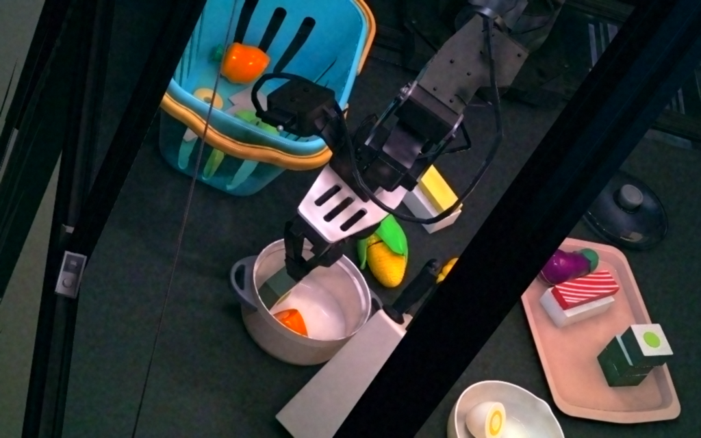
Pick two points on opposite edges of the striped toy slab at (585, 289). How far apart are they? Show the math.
True span ≈ 2.7 cm
Endpoints: (581, 277), (589, 302)
Span in pixels = √((589 - 581)² + (302 - 277)²) = 26 px
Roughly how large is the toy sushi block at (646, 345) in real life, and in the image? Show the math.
True span ≈ 4.5 cm
Endpoints: (637, 324), (656, 366)
Span in pixels = √((656 - 637)² + (366 - 324)²) = 46 px
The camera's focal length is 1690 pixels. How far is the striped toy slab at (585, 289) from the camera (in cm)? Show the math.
Depth = focal length × true span / span in pixels = 1690 × 2.7 / 26 = 175.5 cm
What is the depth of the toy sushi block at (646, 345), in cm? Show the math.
Depth = focal length × true span / span in pixels = 1690 × 4.5 / 46 = 165.3 cm
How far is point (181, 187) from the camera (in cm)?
164.1
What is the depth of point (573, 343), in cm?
171.1
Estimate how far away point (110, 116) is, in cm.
166.4
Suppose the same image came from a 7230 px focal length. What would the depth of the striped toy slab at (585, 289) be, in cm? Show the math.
Depth = focal length × true span / span in pixels = 7230 × 2.7 / 26 = 750.8 cm
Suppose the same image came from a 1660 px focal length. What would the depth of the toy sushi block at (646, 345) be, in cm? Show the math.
Depth = focal length × true span / span in pixels = 1660 × 4.5 / 46 = 162.4 cm
